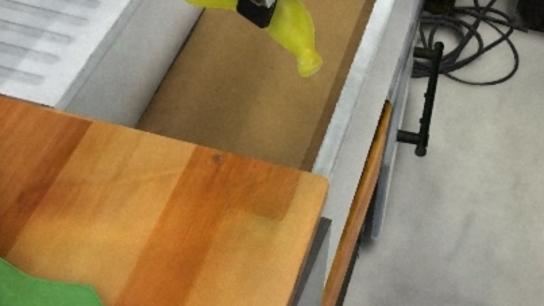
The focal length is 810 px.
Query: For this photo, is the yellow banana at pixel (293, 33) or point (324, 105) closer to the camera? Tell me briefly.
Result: It looks like the yellow banana at pixel (293, 33) is nearer.
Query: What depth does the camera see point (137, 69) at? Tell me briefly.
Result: Point (137, 69) sits about 0.574 m away.
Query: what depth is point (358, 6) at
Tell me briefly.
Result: Maybe 0.657 m.
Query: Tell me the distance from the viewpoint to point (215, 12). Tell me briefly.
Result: It's about 0.675 m away.
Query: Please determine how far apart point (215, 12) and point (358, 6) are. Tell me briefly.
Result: roughly 0.119 m
